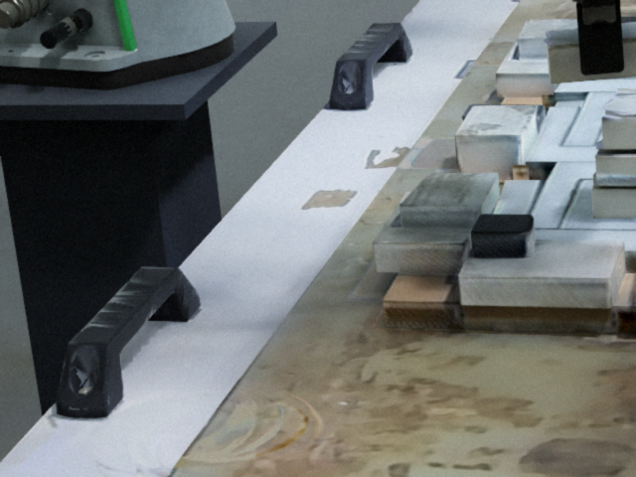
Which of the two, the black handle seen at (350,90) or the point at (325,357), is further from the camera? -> the black handle seen at (350,90)
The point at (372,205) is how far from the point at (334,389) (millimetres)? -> about 266 millimeters
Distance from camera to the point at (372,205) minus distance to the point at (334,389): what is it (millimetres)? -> about 247 millimeters
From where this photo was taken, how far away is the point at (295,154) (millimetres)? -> about 1386 millimeters
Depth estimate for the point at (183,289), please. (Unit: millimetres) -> about 1113 millimeters
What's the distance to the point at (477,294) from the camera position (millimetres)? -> about 1033 millimeters
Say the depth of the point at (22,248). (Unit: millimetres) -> about 1591 millimeters
